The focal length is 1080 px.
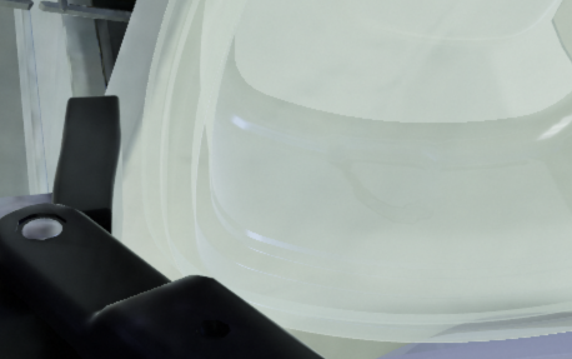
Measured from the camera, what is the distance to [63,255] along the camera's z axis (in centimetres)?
11.0

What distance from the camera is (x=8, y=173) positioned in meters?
0.592

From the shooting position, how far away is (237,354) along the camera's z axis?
9.0 cm

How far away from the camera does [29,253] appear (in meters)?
0.110

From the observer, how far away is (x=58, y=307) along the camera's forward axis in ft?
0.337
